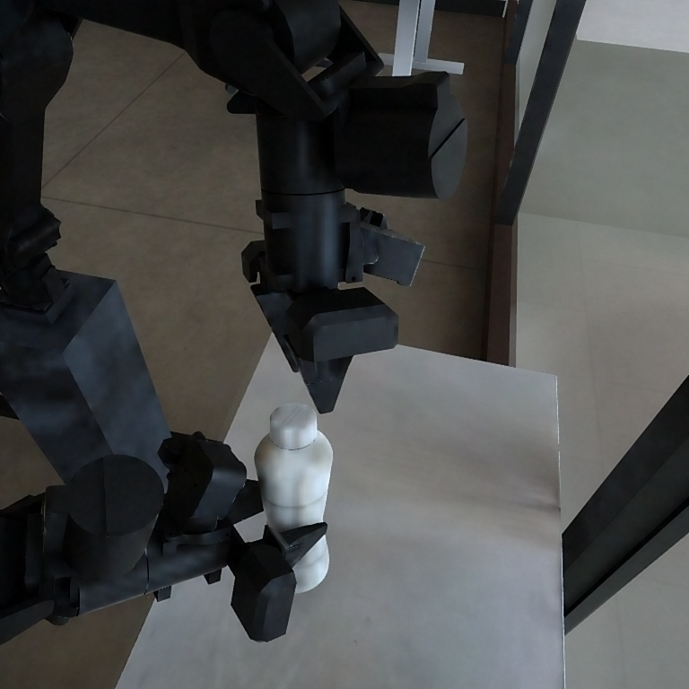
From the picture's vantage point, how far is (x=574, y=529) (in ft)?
2.114

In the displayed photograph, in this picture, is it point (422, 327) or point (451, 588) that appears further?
point (422, 327)

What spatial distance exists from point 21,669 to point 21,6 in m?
1.266

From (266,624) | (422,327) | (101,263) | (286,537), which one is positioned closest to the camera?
(266,624)

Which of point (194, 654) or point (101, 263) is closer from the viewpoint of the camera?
point (194, 654)

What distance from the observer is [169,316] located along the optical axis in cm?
183.0

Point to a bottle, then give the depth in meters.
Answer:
[286,493], 0.453 meters

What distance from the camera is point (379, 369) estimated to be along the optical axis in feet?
2.494

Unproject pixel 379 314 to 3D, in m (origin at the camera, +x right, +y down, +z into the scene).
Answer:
(0.020, -0.018, 0.326)

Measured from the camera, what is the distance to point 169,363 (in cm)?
169.7

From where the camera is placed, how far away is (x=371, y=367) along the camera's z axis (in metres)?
0.762

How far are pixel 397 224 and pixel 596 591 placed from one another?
1.733 meters

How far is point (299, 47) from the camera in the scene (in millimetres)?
297

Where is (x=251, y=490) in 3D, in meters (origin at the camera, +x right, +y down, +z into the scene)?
(-0.084, 0.132, 0.506)

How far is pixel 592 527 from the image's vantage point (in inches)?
23.34

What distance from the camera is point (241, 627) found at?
539mm

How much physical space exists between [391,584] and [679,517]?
0.279 m

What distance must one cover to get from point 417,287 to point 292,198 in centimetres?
164.9
